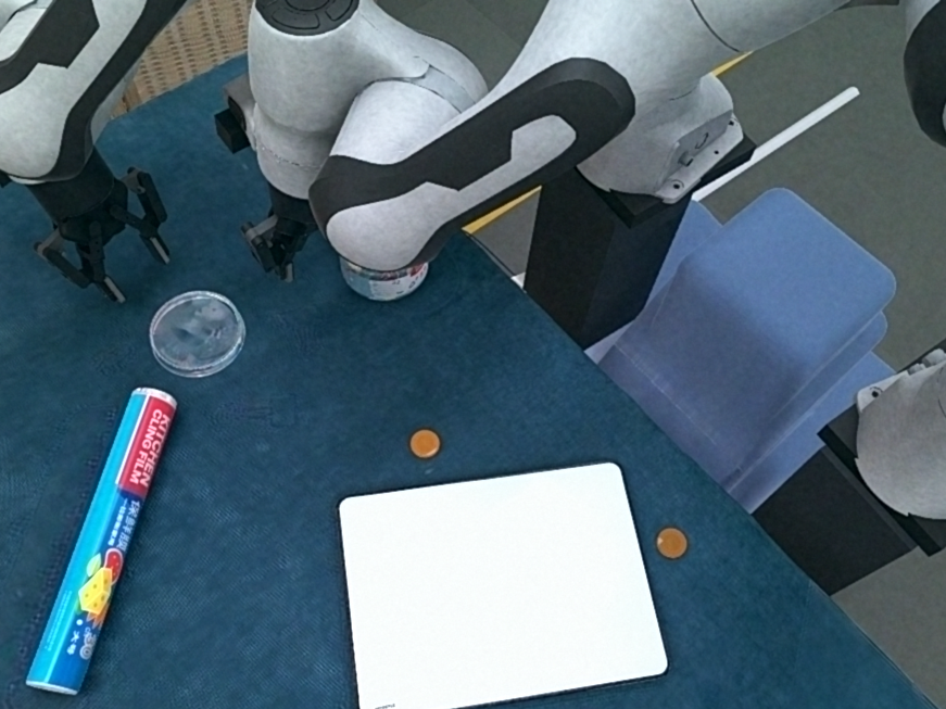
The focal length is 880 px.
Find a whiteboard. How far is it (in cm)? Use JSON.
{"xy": [461, 571], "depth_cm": 87.8}
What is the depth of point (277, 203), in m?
0.771
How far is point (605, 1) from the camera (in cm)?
47.0
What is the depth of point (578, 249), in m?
1.191
